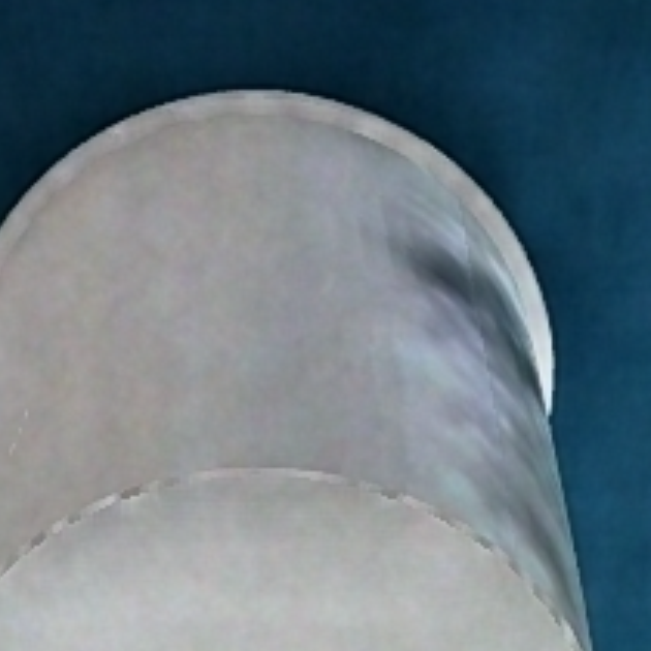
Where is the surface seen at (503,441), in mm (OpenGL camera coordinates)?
(14, -9, -127)

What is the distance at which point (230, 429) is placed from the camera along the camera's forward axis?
0.111 m

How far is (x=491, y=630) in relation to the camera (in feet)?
0.378

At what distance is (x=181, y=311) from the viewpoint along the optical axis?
0.431ft

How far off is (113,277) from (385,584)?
45mm

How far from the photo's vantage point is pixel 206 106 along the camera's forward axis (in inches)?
7.10

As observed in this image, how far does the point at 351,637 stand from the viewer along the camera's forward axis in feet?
0.377

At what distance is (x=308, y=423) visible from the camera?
0.369ft

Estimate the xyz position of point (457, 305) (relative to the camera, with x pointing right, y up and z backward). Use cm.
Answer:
(1.2, 0.2, -14.8)

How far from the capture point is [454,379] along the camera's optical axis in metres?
0.130

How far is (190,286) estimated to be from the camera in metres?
0.136

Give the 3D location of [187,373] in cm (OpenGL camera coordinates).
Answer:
(-1.1, -0.4, -12.0)

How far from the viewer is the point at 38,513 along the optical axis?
11.0 cm
